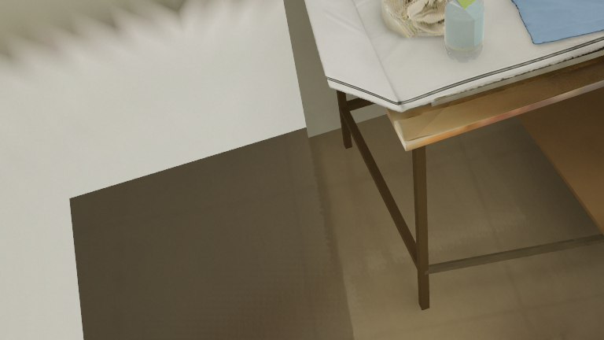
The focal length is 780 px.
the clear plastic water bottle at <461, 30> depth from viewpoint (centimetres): 158
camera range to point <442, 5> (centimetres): 174
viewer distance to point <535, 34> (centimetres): 168
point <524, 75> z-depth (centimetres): 164
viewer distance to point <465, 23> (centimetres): 157
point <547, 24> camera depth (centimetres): 170
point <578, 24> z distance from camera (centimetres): 169
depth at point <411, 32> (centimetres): 174
